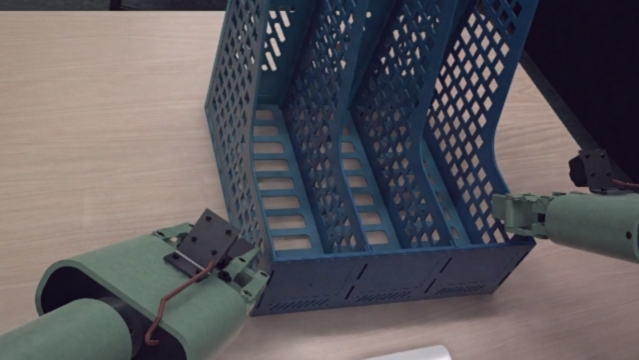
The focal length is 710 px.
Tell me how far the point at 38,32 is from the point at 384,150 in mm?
393

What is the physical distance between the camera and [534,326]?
0.702 metres

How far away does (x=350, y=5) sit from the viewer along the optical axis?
609 mm

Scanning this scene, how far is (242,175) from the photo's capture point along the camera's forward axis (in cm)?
63.9

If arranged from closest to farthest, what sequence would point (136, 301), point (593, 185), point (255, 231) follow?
point (136, 301), point (593, 185), point (255, 231)

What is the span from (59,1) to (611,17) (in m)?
1.437

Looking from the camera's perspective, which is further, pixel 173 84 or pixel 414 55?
pixel 173 84

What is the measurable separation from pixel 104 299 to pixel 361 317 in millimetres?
317

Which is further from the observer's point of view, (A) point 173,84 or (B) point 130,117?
(A) point 173,84

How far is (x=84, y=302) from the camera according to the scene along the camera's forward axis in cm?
35.9

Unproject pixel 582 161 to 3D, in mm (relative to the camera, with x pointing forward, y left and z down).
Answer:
(570, -210, -15)

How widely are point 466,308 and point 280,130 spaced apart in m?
0.268

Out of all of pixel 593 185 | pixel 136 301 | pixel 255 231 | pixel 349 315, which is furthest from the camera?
pixel 349 315

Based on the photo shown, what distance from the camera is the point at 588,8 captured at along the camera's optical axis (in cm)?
195.7

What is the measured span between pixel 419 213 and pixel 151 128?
0.284 m

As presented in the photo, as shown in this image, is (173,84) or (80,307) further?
(173,84)

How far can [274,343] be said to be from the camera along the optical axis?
0.610 meters

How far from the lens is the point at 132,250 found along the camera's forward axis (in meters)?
0.437

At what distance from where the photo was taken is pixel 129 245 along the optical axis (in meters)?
0.442

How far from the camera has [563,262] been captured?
2.521ft

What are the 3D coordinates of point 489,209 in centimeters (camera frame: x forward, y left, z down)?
(70.8, -16.9, 2.9)

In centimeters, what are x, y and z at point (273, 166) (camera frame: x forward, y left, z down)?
(73.9, 4.8, -1.4)

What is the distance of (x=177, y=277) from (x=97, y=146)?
300 millimetres
